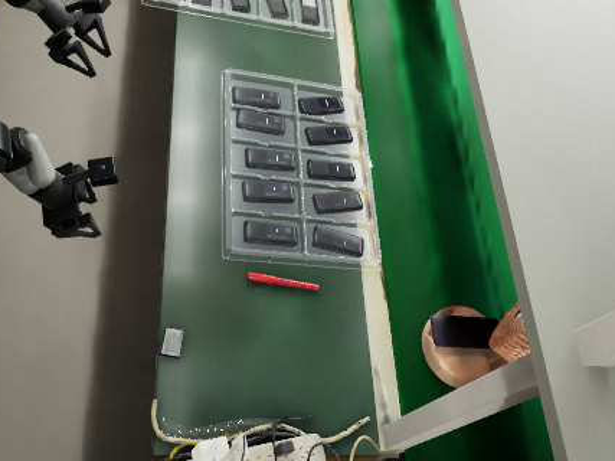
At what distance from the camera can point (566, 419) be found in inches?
26.15

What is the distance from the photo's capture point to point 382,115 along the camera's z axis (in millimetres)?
1522

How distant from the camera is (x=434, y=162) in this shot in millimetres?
1505

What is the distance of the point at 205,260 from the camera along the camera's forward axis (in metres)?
1.196

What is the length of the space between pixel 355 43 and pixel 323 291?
692 millimetres

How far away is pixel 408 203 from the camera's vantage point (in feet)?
4.662

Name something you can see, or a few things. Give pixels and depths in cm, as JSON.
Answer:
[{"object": "black phone", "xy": [278, 127], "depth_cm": 137.9}, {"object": "clear plastic tray", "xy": [283, 213], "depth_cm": 128.0}, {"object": "smartphone", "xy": [464, 329], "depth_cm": 124.7}]

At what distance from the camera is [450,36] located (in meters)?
1.740

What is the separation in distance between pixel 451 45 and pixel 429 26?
0.255ft

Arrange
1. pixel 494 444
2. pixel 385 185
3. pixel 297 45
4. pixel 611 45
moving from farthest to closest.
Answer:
pixel 297 45
pixel 385 185
pixel 494 444
pixel 611 45

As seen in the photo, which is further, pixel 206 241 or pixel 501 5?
pixel 206 241

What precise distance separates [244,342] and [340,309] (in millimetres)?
206

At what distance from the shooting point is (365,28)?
165.0 centimetres

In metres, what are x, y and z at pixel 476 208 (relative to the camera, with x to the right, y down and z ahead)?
(0.386, -0.051, 1.478)

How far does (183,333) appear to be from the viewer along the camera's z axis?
1111mm

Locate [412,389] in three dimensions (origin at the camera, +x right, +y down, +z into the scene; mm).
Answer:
(198, 300, 1212)

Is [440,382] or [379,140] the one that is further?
[379,140]

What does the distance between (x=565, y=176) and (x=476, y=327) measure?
49.4 cm
